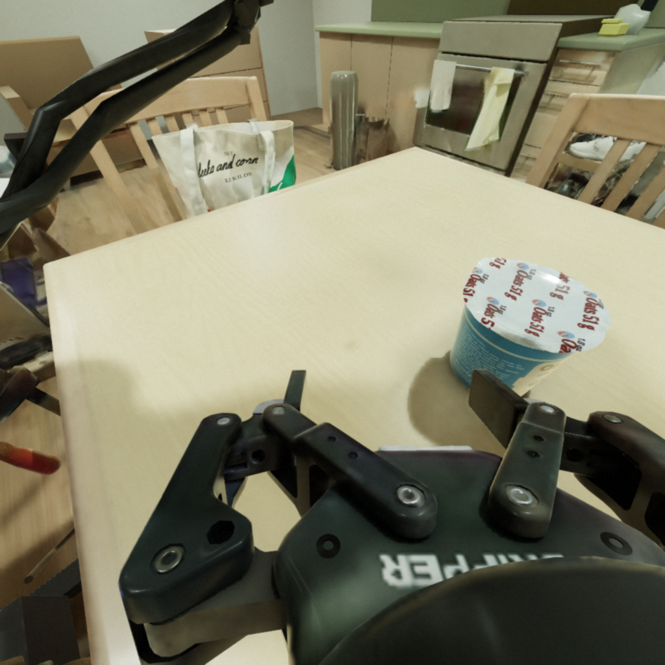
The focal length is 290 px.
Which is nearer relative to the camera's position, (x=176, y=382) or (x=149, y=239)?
(x=176, y=382)

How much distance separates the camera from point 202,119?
2.695ft

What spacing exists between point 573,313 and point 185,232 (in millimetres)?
492

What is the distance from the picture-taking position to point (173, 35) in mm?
73

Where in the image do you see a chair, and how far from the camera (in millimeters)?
[591, 108], 564 millimeters

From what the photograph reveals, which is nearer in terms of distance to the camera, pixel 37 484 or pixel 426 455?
pixel 426 455

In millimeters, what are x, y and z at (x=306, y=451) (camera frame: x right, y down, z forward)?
(-8, 35, 87)

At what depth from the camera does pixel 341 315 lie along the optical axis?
0.33 metres

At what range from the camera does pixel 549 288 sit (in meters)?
0.23

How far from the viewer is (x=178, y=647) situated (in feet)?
0.19

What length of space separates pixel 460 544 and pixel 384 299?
0.970 ft

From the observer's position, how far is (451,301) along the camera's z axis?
0.34 metres

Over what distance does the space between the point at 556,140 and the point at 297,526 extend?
0.84m

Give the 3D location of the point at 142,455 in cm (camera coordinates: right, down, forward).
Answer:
(-14.9, 9.7, 23.2)

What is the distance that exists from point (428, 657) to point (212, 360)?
0.29 metres

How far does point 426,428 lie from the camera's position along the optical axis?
240 mm

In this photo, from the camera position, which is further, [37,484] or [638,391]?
[37,484]

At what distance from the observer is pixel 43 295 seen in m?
1.33
